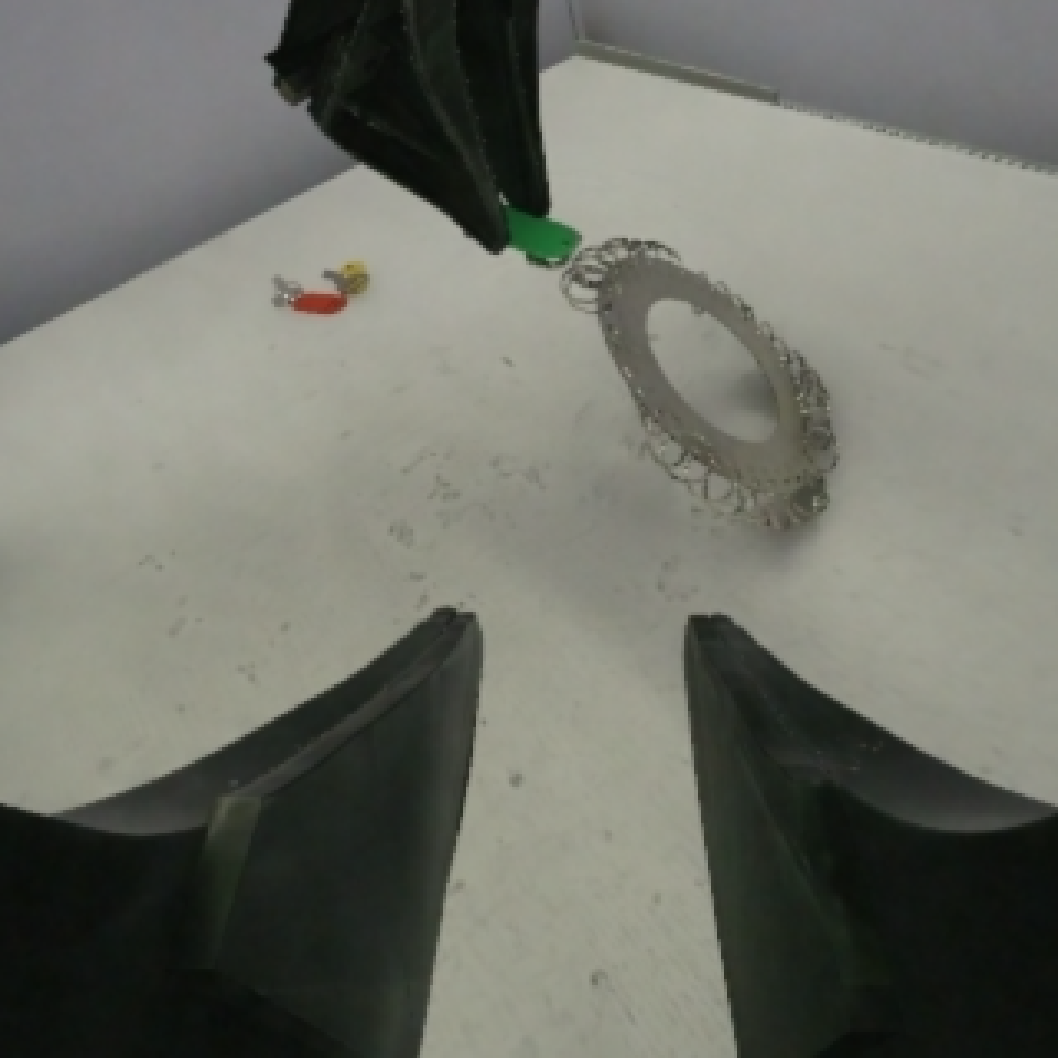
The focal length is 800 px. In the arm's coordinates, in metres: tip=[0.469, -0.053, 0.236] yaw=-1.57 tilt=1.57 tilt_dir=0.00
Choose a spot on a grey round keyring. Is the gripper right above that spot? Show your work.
Grey round keyring: at (788, 461)
Where the gripper would land: (701, 920)
Gap right in the picture: about 0.061 m
Gap up in the picture: about 0.186 m
Picture right, in the arm's axes = (cos(yaw), sin(yaw)) = (cos(-1.57), sin(-1.57)) = (0.001, -1.000)
Picture up, in the arm's axes = (-sin(yaw), cos(yaw)) = (1.000, 0.001)
Move = gap right * picture right + gap up * picture up = 0.061 * (0.001, -1.000) + 0.186 * (1.000, 0.001) = (0.186, -0.061) m
New position = tip + move = (0.469, -0.053) + (0.186, -0.061) = (0.655, -0.114) m
Length of the move = sqrt(0.186^2 + (-0.061)^2) = 0.196 m
Lined up (within 0.02 m)? 0.196 >= 0.02, so no
